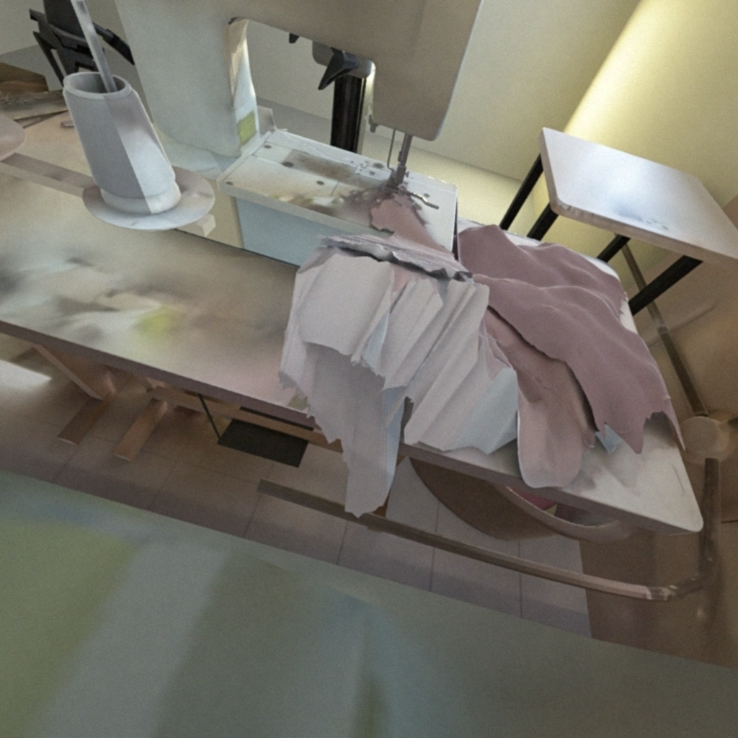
Depth estimate for the thread stand @ (65, 179), please.

23.8 cm.

depth check: point (140, 109) vs point (429, 102), which is farther

Point (429, 102).

the depth at the grey thread cone @ (107, 133)?

18.1 cm.

What's the depth of point (726, 194) in this frame?

99.3 cm.

